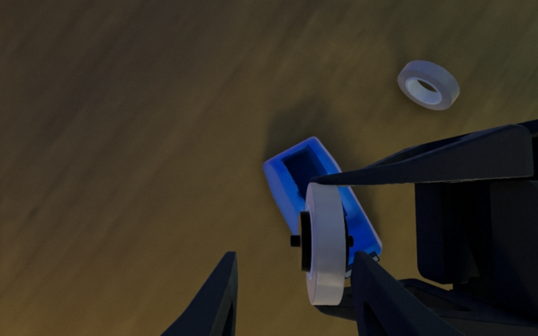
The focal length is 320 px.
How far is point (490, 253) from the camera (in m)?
0.158
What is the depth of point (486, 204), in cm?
16.1
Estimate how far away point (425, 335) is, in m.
0.062
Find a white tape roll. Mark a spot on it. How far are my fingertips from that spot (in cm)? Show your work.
Where the fingertips would meet: at (294, 264), depth ≈ 10.6 cm
White tape roll: at (328, 202), depth ≈ 11.6 cm
Ahead = object depth - fingertip depth = 11.6 - 10.6 = 1.0 cm
Right of the fingertips ≈ 1.3 cm
Down from the fingertips ≈ -2.0 cm
Total distance = √(ahead² + right² + down²) = √(1.0² + 1.3² + (-2.0)²) = 2.6 cm
